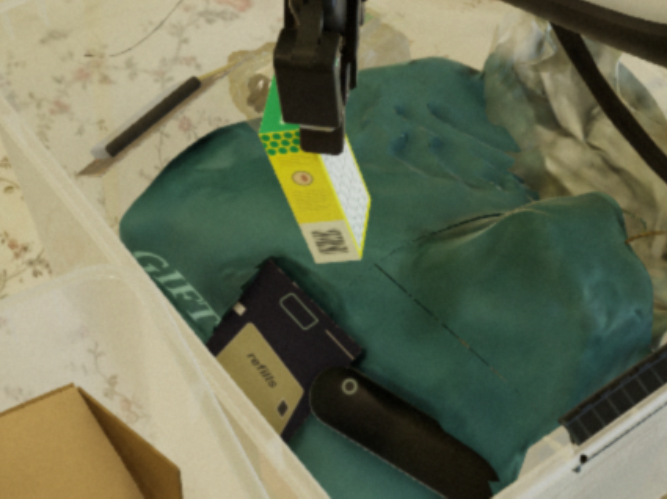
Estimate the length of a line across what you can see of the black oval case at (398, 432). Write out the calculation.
Actual span ≈ 13.0 cm
Endpoints: (314, 380), (490, 489)
Apparent span = sqrt((490 - 314)^2 + (489 - 380)^2) = 207 px
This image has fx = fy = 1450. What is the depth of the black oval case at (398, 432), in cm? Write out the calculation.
Distance = focal length * actual span / apparent span = 1450 * 13.0 / 207 = 91.1 cm
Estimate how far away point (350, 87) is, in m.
0.754
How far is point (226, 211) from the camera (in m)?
0.968
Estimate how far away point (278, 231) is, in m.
0.943
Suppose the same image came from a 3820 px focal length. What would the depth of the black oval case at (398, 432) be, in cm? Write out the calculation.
Distance = focal length * actual span / apparent span = 3820 * 13.0 / 207 = 239.9 cm
